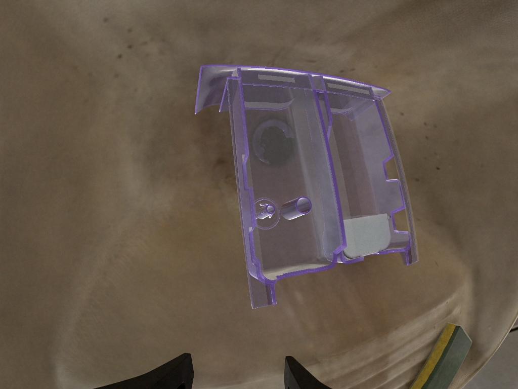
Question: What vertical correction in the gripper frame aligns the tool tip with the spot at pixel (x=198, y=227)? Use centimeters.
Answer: up 3.2

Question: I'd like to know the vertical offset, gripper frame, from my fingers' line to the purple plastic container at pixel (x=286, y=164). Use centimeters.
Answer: up 10.1

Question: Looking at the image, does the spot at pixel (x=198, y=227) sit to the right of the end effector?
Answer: no

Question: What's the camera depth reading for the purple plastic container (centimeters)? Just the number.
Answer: 25.8

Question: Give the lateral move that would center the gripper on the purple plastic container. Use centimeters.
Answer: right 3.7

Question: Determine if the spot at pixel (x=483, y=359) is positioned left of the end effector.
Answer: no

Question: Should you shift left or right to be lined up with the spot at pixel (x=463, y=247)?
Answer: right

